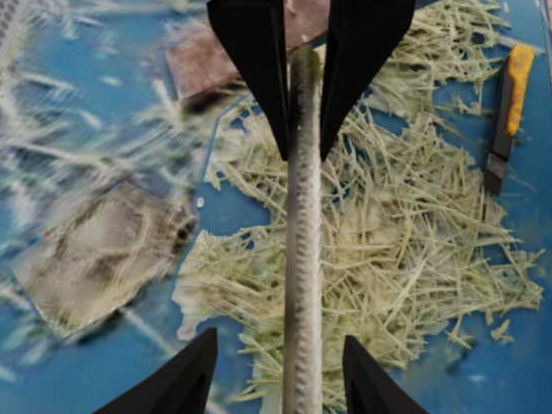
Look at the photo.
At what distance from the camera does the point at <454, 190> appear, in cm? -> around 22.7 cm
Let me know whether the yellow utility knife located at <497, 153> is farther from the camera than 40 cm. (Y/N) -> N
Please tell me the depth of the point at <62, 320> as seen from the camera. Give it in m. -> around 0.230 m
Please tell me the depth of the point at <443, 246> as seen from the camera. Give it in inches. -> around 8.7 in
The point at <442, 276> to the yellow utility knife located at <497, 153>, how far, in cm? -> around 12.4 cm
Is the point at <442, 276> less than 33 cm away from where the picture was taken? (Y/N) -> Y
